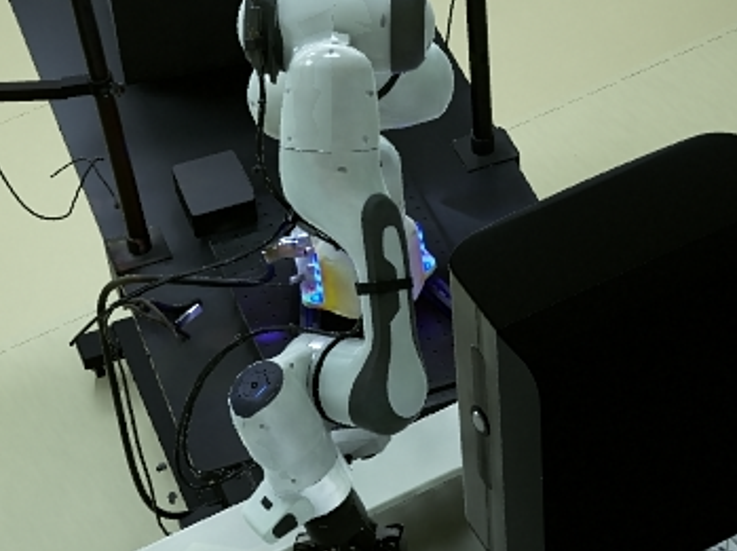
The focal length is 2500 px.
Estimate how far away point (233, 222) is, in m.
3.530
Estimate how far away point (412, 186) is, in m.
3.563
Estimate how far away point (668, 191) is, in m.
2.393
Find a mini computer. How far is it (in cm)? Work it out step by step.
Position in the image: (227, 199)
Opposite edges: (181, 203), (250, 183)
Apparent size = √((250 - 181)² + (203 - 183)²) = 72 px
Physical size ≈ 10.1 cm
Depth = focal length × physical size / apparent size = 2500 × 10.1 / 72 = 350.7 cm
